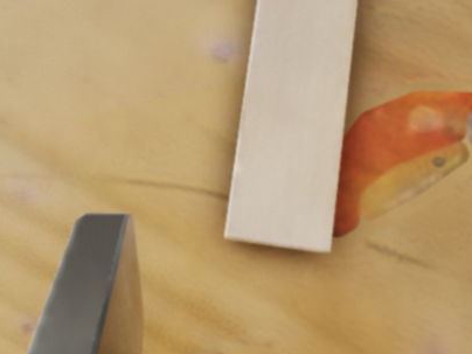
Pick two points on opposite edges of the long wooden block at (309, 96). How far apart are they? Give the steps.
Real span ~ 2.4 cm
Edge pixels: (245, 88), (346, 101)
Span in the image = sqrt((346 - 245)**2 + (101 - 88)**2) = 102 px
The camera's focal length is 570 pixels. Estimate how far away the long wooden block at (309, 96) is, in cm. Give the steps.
Distance = focal length * real span / span in the image = 570 * 2.4 / 102 = 13.4 cm
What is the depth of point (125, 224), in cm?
6.7
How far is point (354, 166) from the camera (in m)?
0.148
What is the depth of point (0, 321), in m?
0.140
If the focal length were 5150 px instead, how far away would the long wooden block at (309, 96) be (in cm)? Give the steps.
Distance = focal length * real span / span in the image = 5150 * 2.4 / 102 = 121.2 cm
